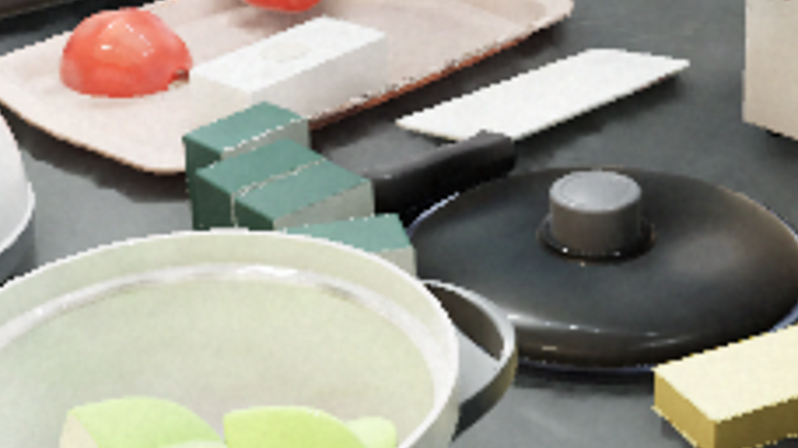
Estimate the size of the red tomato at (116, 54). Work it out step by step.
Physical size: about 5.2 cm
Edges: (63, 54), (191, 54)
Size in the image = 191 - 63 = 128 px
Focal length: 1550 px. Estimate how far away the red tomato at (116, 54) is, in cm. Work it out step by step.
Distance = focal length * physical size / size in the image = 1550 * 5.2 / 128 = 63.0 cm
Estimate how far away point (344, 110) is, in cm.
57.4
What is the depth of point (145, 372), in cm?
39.1
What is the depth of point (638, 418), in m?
0.397
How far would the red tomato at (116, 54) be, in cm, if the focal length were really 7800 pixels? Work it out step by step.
Distance = focal length * physical size / size in the image = 7800 * 5.2 / 128 = 316.9 cm
